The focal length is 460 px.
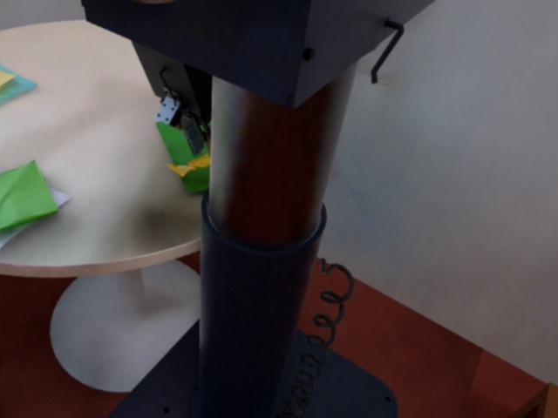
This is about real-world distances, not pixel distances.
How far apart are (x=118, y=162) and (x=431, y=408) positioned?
1.09m

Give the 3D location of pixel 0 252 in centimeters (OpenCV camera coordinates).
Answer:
(-36.9, 5.7, 59.0)

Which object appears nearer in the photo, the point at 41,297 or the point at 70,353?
the point at 70,353

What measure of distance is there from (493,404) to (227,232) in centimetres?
118.0

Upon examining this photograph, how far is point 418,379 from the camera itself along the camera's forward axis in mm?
1352

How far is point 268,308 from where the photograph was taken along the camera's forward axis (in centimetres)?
58.3

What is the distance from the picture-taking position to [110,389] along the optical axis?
3.922ft

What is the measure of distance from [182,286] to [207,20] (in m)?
1.26

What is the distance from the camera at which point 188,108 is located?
0.61m

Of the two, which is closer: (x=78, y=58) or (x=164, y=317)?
(x=78, y=58)

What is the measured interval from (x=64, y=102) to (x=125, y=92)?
0.390ft

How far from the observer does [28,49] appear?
0.99 metres

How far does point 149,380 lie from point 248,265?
591mm

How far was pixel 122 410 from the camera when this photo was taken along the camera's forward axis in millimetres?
916

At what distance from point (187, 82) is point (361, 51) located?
0.29 m

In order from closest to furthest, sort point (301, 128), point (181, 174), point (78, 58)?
point (301, 128) → point (181, 174) → point (78, 58)

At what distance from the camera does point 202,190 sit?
2.364 feet

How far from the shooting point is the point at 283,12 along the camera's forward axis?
239mm

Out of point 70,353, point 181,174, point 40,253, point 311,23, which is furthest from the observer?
point 70,353

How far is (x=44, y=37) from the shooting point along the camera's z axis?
1.04 metres

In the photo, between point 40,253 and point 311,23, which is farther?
point 40,253

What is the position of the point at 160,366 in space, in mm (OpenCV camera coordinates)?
(-260, 347, 994)

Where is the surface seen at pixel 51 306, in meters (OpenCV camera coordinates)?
(-0.693, 0.298, 1.361)
